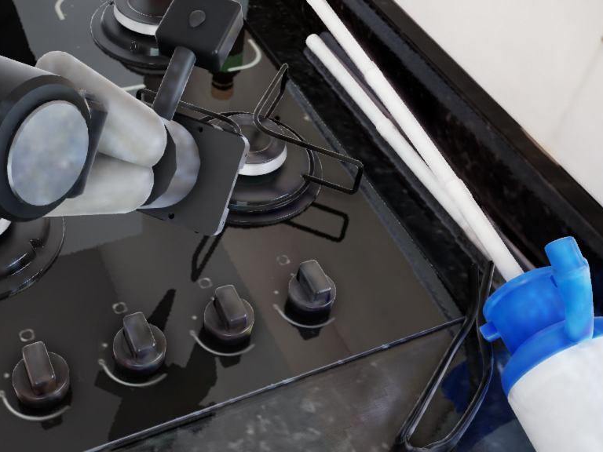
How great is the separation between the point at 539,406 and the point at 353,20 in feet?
1.466

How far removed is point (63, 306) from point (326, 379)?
0.206 meters

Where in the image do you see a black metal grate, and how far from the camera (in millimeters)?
(308, 178), 675 millimeters

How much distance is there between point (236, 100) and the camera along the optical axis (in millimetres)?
762

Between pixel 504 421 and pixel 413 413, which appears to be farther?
pixel 504 421

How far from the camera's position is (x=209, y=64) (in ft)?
1.489

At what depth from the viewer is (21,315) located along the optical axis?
551mm

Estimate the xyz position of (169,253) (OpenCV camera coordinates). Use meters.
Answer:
(-0.108, 0.023, 0.612)

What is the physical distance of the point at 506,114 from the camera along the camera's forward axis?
644mm

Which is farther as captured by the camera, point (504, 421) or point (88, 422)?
point (504, 421)

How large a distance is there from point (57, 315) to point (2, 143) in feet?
0.973

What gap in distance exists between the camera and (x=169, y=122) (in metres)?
0.442

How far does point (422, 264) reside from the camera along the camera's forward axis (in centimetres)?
64.6

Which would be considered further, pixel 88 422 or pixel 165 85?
pixel 88 422

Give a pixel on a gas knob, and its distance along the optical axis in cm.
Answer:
(34,389), 48.7 cm

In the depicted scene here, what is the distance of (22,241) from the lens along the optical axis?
57.8 centimetres

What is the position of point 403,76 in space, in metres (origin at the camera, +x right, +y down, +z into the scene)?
(0.097, -0.144, 0.728)

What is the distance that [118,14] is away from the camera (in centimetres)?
79.0

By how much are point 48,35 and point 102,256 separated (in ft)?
1.046

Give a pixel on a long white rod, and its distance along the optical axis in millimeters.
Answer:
[390, 137], 747 millimeters
